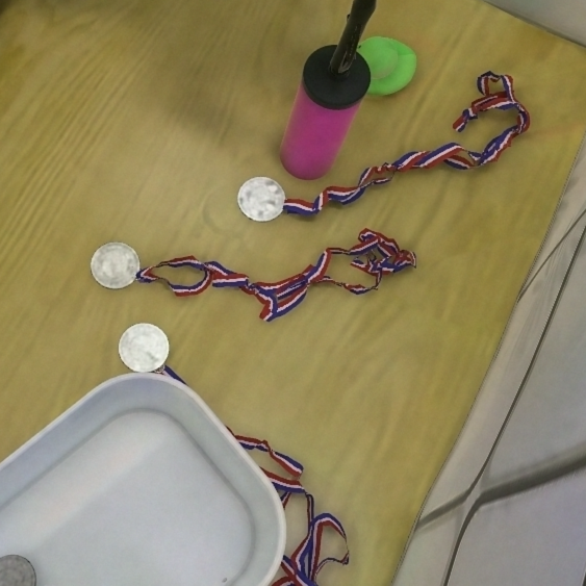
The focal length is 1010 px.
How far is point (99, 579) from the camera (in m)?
0.67
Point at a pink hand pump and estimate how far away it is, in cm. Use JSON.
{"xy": [311, 147], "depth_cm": 71.1}
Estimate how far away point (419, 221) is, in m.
0.76
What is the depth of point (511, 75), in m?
0.80
